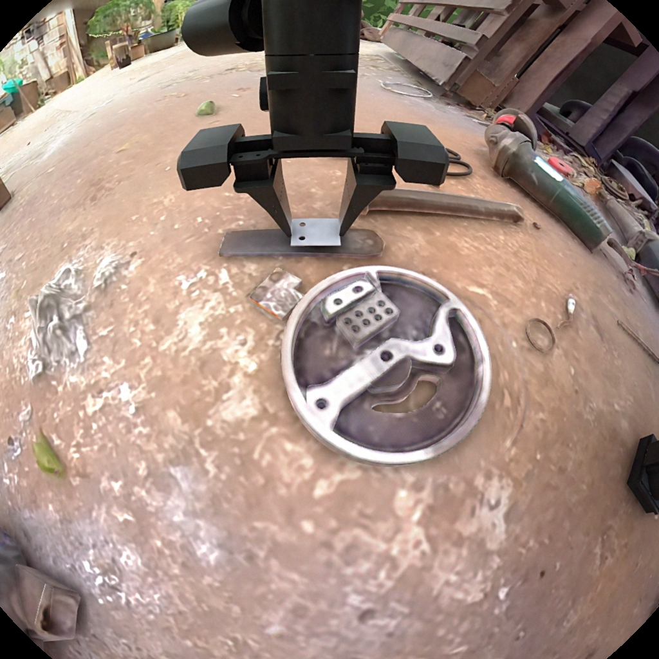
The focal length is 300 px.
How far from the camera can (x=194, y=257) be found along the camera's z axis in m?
0.257

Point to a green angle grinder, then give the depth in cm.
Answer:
[505,138], 32.9 cm

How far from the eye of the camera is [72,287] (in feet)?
0.744

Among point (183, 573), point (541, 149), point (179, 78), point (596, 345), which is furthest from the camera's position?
point (179, 78)

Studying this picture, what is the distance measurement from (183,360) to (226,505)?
110 mm

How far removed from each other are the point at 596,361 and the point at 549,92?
68.2cm

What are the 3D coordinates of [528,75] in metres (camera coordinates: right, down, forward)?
(0.518, -0.662, 0.443)

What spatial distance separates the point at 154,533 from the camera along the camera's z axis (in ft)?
0.457

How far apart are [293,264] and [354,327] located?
0.090 m

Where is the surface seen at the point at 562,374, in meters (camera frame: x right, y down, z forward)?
(0.214, 0.042, 0.213)

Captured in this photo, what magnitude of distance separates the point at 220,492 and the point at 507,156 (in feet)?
1.733

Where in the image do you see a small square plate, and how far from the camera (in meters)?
(316,229), 0.255 meters

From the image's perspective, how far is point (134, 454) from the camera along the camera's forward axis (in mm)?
165

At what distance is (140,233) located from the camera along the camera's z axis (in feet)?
0.898

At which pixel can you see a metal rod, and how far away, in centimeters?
(441, 200), 29.3 centimeters

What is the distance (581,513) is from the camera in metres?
0.148

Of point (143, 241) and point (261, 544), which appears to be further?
point (143, 241)

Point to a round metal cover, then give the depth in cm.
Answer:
[326,374], 19.5 cm

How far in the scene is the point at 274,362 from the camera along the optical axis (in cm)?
20.8

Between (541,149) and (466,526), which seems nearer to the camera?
(466,526)

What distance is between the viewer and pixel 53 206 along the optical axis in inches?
12.54
